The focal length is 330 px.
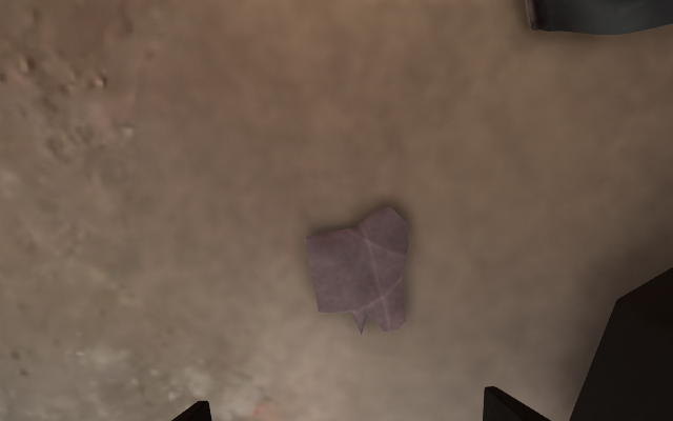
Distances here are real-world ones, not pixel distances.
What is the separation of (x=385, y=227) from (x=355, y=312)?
5.0 centimetres

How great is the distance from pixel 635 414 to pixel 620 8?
0.171m

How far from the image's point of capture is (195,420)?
0.282 ft

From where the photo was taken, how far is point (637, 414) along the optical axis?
142 mm

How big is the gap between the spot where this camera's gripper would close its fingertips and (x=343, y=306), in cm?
8.6

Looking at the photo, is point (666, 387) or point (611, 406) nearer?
point (666, 387)

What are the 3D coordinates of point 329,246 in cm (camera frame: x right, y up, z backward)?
(-0.4, -1.9, -17.4)

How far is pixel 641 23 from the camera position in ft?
0.454

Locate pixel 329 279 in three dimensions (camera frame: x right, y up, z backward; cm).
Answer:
(-0.4, -3.7, -17.8)

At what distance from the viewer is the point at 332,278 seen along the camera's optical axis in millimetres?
178

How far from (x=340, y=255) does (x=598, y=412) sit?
14.5cm

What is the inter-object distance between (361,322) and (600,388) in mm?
119

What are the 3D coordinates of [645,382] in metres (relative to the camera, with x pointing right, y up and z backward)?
(0.131, -0.073, -0.141)

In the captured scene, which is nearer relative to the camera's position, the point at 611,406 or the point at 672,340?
the point at 672,340

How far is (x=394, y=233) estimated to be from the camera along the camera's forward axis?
17.2 centimetres

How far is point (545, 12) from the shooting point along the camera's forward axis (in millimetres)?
144

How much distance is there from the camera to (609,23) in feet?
0.462

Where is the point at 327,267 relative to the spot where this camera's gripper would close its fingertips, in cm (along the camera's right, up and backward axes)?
(-0.8, 2.8, -7.9)

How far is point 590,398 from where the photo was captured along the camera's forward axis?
165 mm

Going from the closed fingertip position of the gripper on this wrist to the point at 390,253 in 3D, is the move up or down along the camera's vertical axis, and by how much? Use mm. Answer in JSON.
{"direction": "up", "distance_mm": 36}

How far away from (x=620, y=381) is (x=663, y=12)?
0.522 ft

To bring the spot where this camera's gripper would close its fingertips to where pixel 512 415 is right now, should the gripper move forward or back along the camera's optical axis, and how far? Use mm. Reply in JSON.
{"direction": "back", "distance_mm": 18}

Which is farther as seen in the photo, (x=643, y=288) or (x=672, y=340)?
(x=643, y=288)

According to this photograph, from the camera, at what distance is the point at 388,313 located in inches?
7.20
